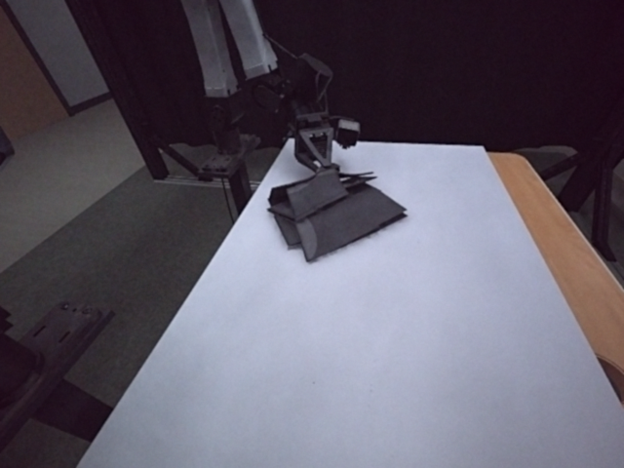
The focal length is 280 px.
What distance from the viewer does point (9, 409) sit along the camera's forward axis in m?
0.287

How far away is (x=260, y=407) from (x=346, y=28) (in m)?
1.423

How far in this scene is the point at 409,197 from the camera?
0.548m

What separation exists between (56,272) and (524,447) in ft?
5.812

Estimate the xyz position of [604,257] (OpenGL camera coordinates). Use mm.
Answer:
(1256, -103, -1191)

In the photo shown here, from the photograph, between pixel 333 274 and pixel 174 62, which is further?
pixel 174 62

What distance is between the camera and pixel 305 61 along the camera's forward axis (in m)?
0.523

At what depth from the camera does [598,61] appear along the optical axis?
112.9 cm

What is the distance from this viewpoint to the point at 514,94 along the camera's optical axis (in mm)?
1267

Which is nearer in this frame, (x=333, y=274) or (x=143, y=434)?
(x=143, y=434)

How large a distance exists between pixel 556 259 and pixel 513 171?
10.95 inches

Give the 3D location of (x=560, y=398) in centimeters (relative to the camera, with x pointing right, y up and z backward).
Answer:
(25.0, -16.6, -27.9)

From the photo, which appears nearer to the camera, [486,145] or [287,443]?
[287,443]

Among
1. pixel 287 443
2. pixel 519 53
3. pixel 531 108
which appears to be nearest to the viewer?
pixel 287 443

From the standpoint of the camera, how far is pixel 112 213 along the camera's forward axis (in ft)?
5.453

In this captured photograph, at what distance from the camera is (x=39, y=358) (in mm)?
317

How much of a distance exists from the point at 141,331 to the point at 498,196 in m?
1.228

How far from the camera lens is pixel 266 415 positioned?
0.281 m

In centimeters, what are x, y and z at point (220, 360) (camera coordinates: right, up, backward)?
(-10.7, -14.9, -32.6)

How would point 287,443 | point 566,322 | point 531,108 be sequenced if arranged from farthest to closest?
point 531,108
point 566,322
point 287,443

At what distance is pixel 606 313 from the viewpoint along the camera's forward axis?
359mm

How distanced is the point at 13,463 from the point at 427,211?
1286mm

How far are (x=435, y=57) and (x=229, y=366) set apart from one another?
1425 millimetres
